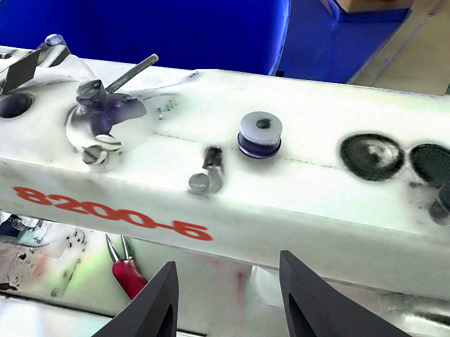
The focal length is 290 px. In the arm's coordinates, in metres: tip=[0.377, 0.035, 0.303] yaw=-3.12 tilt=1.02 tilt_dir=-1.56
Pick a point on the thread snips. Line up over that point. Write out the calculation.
Thread snips: at (130, 282)
Where the gripper would land: (227, 331)
Gap right in the picture: about -0.116 m
Gap up in the picture: about 0.058 m
Picture right, in the arm's axes = (cos(yaw), sin(yaw)) = (cos(-3.12), sin(-3.12)) = (-1.000, -0.022)
Picture up, in the arm's axes = (-sin(yaw), cos(yaw)) = (0.022, -1.000)
Move = gap right * picture right + gap up * picture up = -0.116 * (-1.000, -0.022) + 0.058 * (0.022, -1.000) = (0.117, -0.055) m
Goal = tip + move = (0.377, 0.035) + (0.117, -0.055) = (0.494, -0.020) m
Distance to move = sqrt(0.117^2 + (-0.055)^2) = 0.129 m
Lined up before moving (within 0.02 m)? 0.129 >= 0.02, so no
